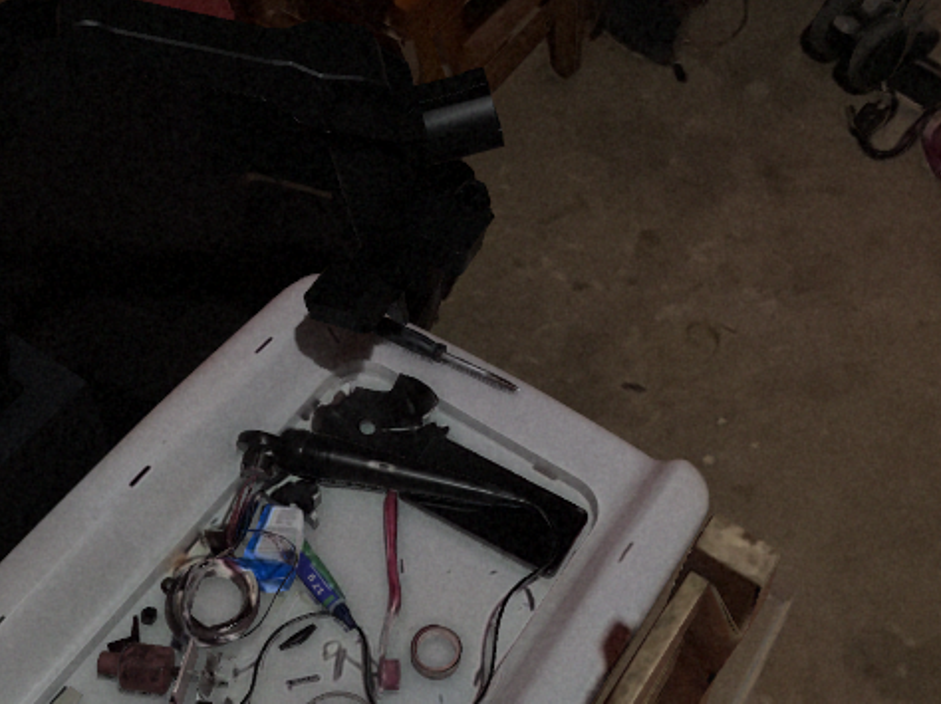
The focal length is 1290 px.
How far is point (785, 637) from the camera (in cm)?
155.2
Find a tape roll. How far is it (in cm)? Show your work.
Pixel: (423, 671)
Edge pixels: (436, 624), (436, 679)
Span in pixels = 679 − 624 = 55 px
Physical span ≈ 4.1 cm
Distance = focal length × physical span / span in pixels = 1290 × 4.1 / 55 = 96.2 cm
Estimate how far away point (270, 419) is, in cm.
111.3
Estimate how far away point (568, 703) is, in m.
0.910
